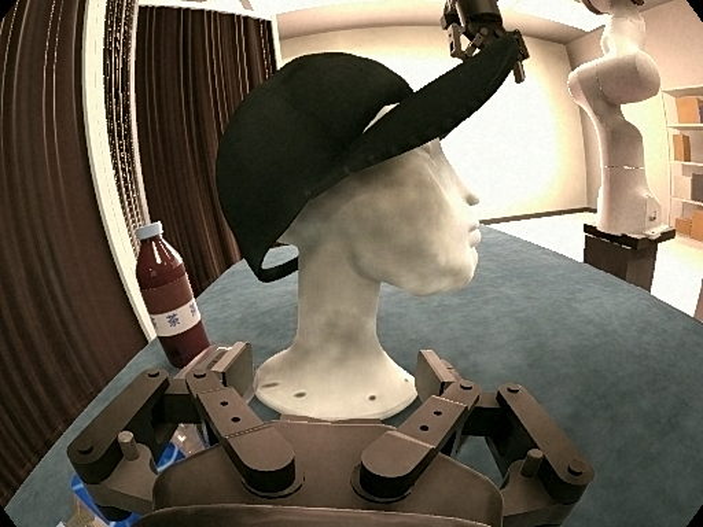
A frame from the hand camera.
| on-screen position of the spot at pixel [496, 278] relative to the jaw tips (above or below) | above |
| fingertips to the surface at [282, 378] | 10 cm |
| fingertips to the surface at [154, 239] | 24 cm |
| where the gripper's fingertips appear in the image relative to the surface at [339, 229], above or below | below |
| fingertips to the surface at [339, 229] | 8 cm |
